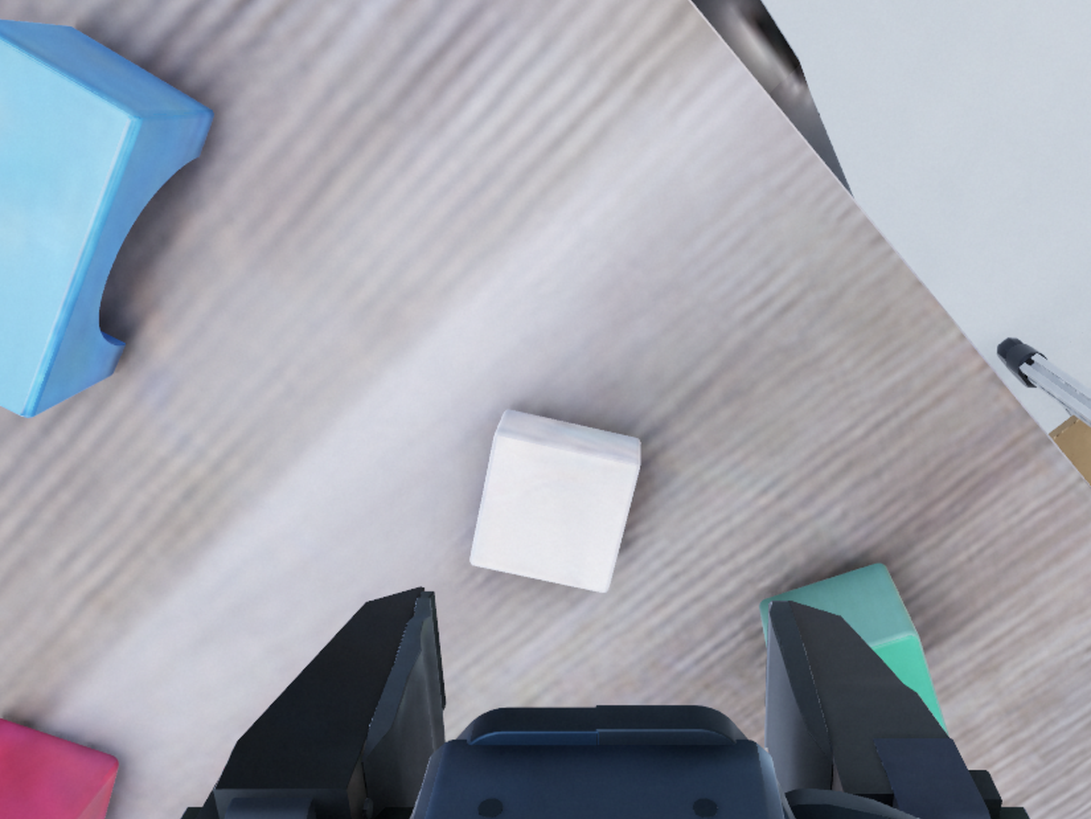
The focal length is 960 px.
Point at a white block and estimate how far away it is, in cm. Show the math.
Position in the image: (557, 510)
Opposite edges: (539, 579), (572, 423)
Apparent span = √((572 - 539)² + (579 - 423)²) = 159 px
Actual span ≈ 3.3 cm
Distance from the camera = focal length · actual span / apparent span = 960 · 3.3 / 159 = 19.9 cm
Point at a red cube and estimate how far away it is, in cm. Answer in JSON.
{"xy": [19, 799], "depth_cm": 20.9}
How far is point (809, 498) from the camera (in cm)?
20.7
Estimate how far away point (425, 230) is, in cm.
18.8
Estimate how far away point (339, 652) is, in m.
0.130
